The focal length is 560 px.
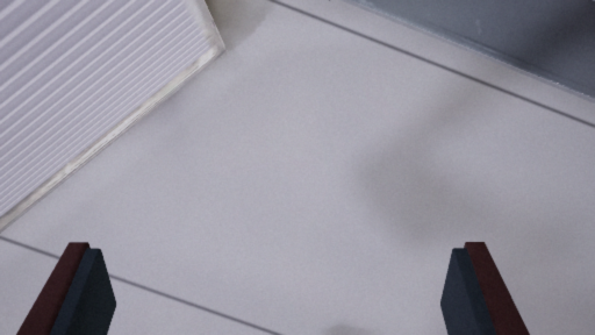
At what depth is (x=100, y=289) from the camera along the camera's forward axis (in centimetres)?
12.5

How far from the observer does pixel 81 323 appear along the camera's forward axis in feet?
0.374

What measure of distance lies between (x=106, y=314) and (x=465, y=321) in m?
0.079

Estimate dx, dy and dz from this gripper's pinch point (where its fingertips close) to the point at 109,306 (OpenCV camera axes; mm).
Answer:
(-39, 15, -11)

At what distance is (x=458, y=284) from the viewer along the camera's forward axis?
0.120m

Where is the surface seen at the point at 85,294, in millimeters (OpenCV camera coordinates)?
(-44, 26, 116)

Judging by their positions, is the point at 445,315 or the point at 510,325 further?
the point at 445,315

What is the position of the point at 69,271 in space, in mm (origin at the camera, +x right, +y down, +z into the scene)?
(-48, 22, 118)

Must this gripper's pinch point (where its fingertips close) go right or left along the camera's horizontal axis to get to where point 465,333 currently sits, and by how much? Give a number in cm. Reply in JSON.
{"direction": "right", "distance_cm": 3.9}

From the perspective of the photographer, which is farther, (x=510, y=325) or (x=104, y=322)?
(x=104, y=322)

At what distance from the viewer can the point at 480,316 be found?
10.9cm

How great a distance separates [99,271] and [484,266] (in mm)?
83

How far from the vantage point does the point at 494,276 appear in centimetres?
11.7

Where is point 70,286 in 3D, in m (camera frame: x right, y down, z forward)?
(-0.047, 0.024, 0.115)

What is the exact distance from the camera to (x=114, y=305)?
0.440 ft

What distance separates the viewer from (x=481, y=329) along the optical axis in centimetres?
10.7

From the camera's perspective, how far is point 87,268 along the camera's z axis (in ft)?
0.392

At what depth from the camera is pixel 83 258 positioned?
0.122 meters

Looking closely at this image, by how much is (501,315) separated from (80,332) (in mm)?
83

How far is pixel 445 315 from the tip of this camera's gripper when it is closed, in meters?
0.044

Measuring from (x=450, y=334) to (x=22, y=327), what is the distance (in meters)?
0.089
